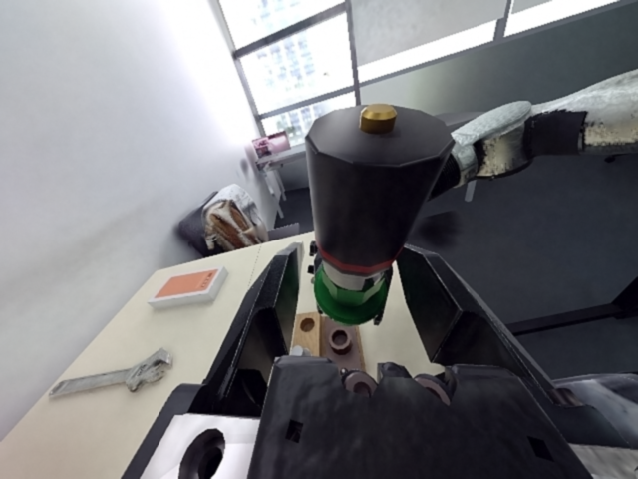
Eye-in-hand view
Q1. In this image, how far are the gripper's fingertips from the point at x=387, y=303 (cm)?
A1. 30.3 cm

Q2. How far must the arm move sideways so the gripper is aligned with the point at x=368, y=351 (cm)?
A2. 5.7 cm right

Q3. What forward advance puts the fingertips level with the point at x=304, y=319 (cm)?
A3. 12.0 cm

